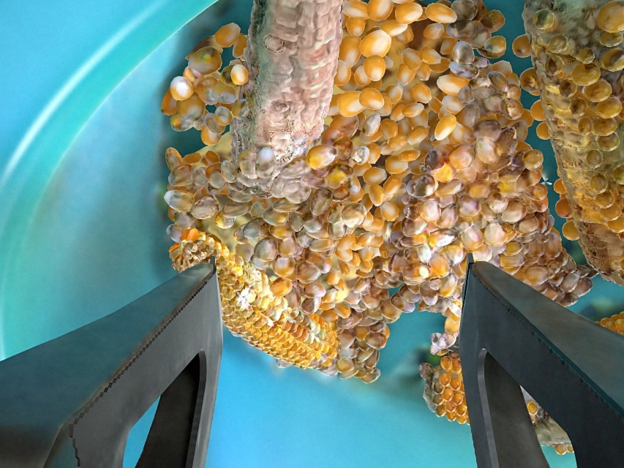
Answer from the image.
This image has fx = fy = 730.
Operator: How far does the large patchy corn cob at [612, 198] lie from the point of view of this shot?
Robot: 26.0 cm.
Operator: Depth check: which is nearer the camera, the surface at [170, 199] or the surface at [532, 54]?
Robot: The surface at [532, 54].
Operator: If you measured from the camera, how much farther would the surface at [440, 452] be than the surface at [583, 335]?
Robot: 30.6 cm.
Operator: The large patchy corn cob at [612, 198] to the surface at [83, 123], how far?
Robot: 19.0 cm.
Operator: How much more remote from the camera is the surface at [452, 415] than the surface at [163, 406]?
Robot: 25.2 cm.
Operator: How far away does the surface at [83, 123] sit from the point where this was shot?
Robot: 15.0 cm.
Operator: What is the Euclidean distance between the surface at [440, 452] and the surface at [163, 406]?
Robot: 30.5 cm.
